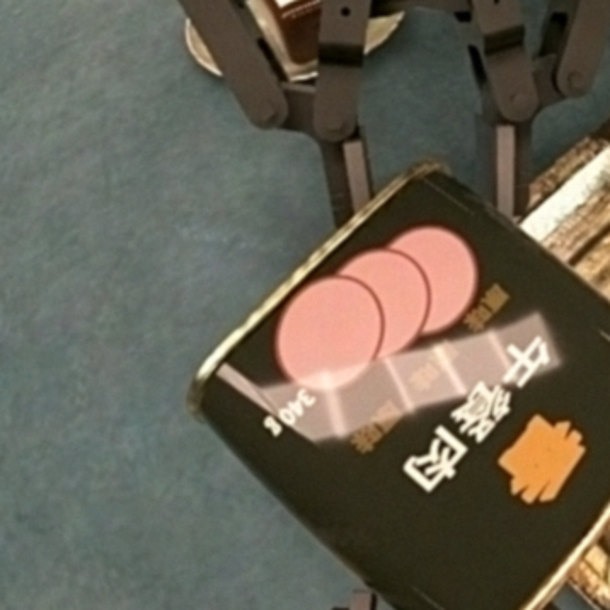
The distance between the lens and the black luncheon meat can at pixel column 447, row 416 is ninety-seven millimetres.
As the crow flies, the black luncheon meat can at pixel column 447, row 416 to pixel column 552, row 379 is twenty-five millimetres.
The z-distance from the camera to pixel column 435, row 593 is eighty-six millimetres.
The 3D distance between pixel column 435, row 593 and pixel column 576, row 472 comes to thirty-nine millimetres.
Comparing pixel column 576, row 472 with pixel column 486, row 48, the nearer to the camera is pixel column 576, row 472.
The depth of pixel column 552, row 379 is ninety-five millimetres.
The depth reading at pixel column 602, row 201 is two hundred eight millimetres.
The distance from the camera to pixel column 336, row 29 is one hundred ten millimetres.
